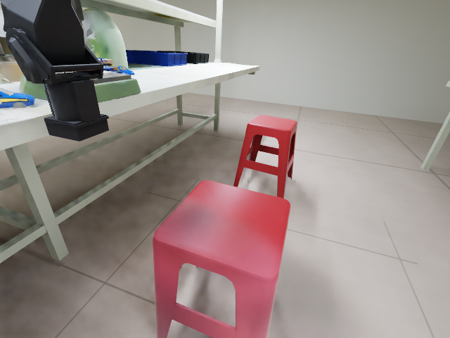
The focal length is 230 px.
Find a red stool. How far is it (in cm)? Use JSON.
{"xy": [207, 220], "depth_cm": 58.9}
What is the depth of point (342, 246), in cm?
114.4
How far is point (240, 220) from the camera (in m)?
0.598
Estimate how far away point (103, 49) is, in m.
1.111
